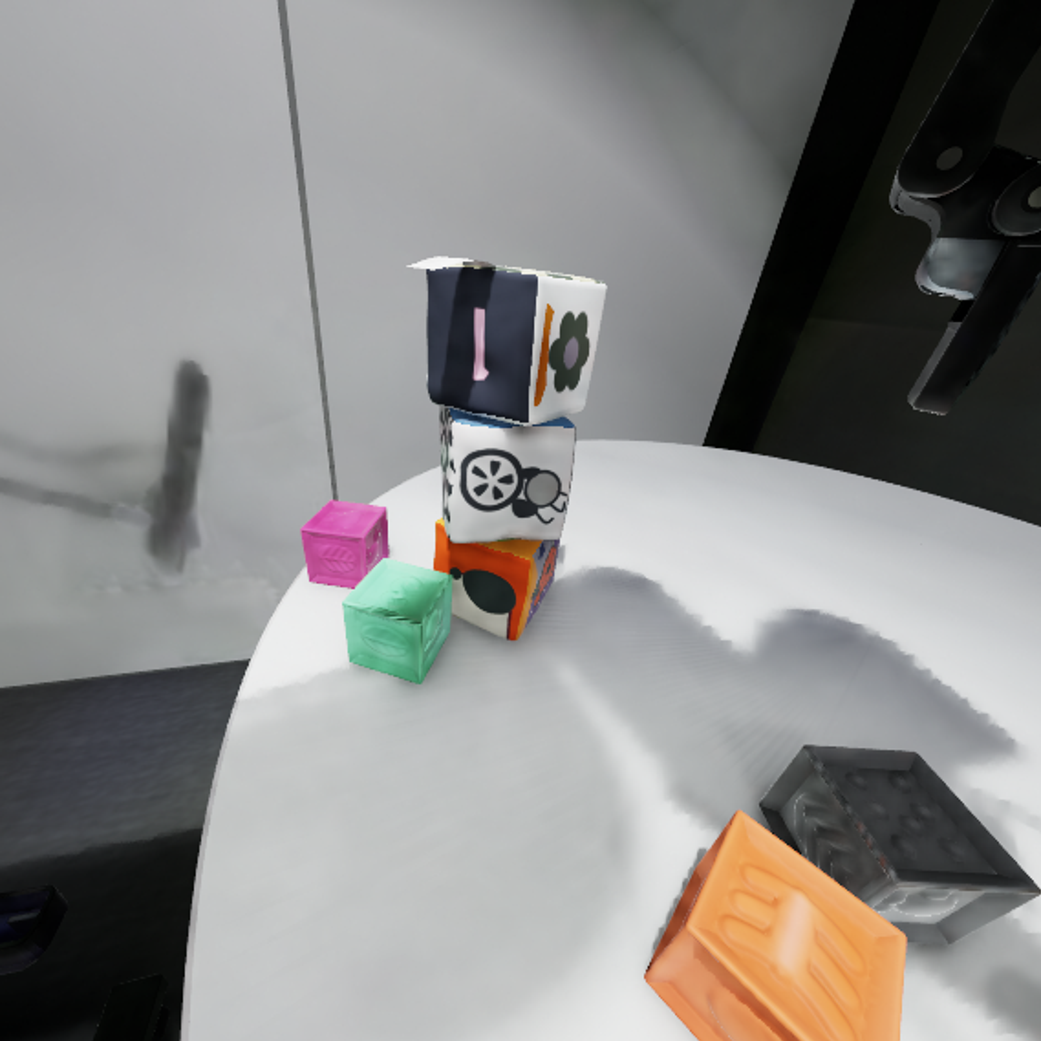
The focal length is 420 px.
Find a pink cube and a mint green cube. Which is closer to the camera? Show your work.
Pink cube: at (354, 540), depth: about 33.3 cm
Mint green cube: at (388, 621), depth: about 26.1 cm
Comparison: 26.1 < 33.3
Answer: mint green cube
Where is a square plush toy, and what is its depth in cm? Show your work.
Position in the image: (496, 498)
Opposite edges: (443, 474), (572, 474)
Span in the image = 572 - 443 = 129 px
Actual span: about 8.1 cm
Distance = focal length * actual span / span in the image = 420 * 8.1 / 129 = 26.4 cm
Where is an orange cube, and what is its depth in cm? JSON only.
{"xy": [743, 966], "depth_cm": 13.1}
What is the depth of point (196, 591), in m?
1.04
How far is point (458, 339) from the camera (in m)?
0.24
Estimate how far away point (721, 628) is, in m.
0.35
